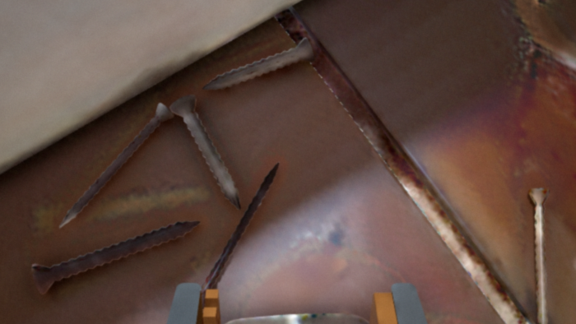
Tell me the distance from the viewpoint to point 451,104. Around 15.5 cm.
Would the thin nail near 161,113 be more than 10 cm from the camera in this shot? yes
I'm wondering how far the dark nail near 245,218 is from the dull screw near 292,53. They're about 3.9 cm apart.
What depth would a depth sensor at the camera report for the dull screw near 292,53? Roughly 15.4 cm from the viewpoint.
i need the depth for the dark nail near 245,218 Maybe 14.4 cm.
